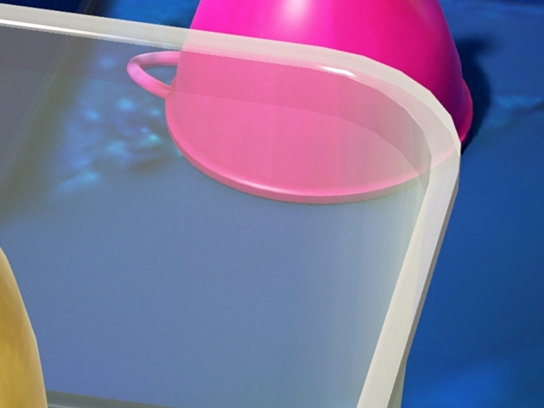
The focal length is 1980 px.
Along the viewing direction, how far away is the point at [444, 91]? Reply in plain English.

The range from the camera to the point at [444, 91] is 15.7 inches.

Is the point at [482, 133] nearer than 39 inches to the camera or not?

yes

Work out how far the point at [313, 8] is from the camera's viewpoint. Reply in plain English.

In this image, the depth of the point at [313, 8] is roughly 15.1 inches.

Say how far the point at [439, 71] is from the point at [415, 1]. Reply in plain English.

Straight-line distance, the point at [439, 71] to the point at [415, 1]: 0.6 inches.

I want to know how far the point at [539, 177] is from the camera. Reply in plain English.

Looking through the camera, the point at [539, 177] is about 15.7 inches away.

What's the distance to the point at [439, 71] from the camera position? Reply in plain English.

The point at [439, 71] has a depth from the camera of 15.6 inches.

